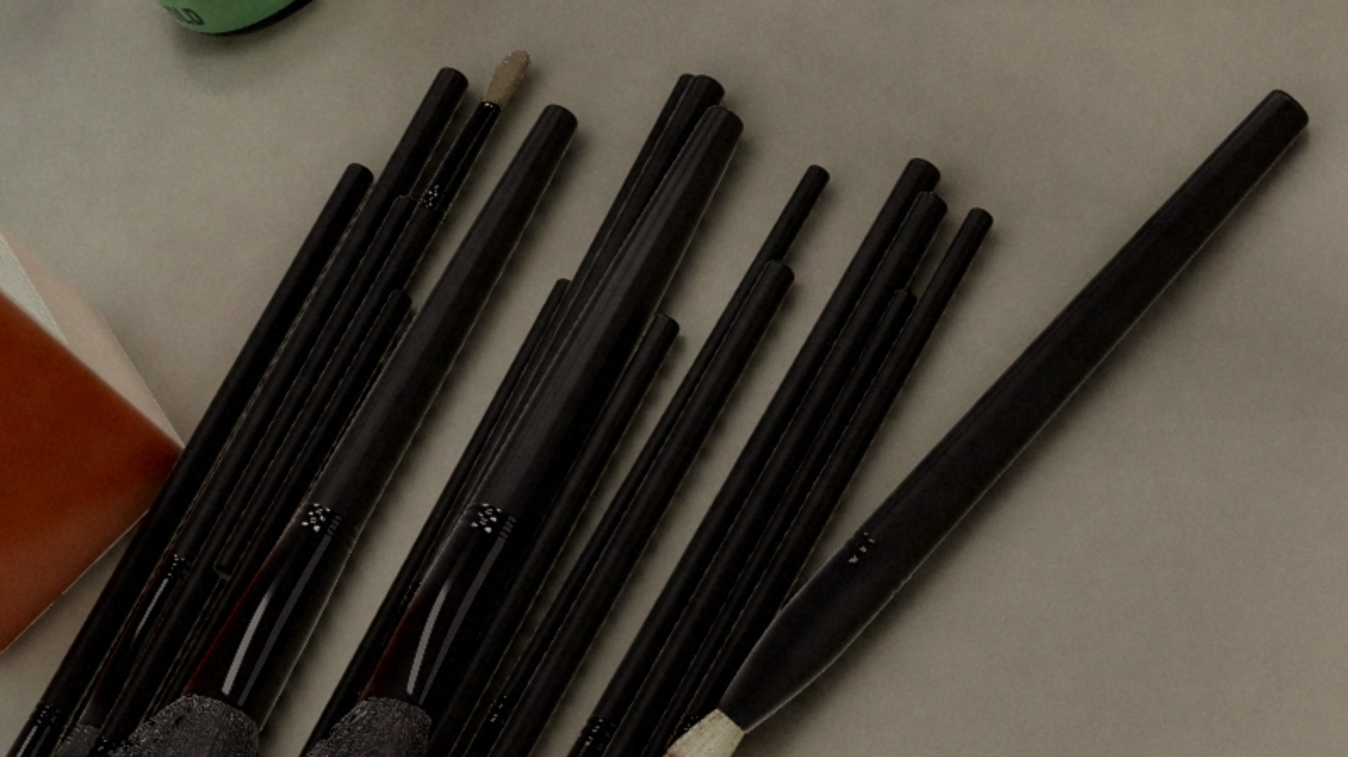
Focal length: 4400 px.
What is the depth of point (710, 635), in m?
0.822
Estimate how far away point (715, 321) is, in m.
0.885
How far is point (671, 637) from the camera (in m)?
0.826
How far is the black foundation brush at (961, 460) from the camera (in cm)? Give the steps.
Actual size ≈ 1.3 cm
Edges: (939, 440), (990, 487)
Apparent size = √((990 - 939)² + (487 - 440)²) = 69 px
Depth = focal length × actual size / apparent size = 4400 × 1.3 / 69 = 82.9 cm
